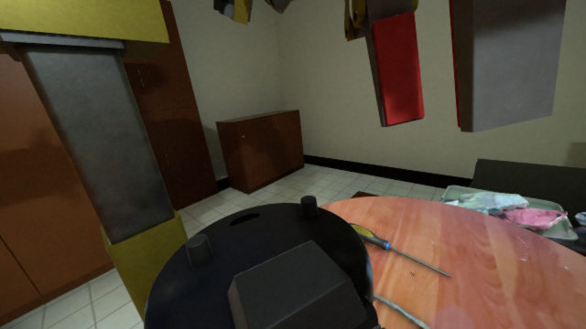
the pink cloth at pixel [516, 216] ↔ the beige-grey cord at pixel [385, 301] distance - 445 mm
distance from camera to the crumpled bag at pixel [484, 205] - 517 mm
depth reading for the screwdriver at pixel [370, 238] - 425 mm
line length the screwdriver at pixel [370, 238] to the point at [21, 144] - 1796 mm
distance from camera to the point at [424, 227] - 468 mm
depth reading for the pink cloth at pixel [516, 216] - 488 mm
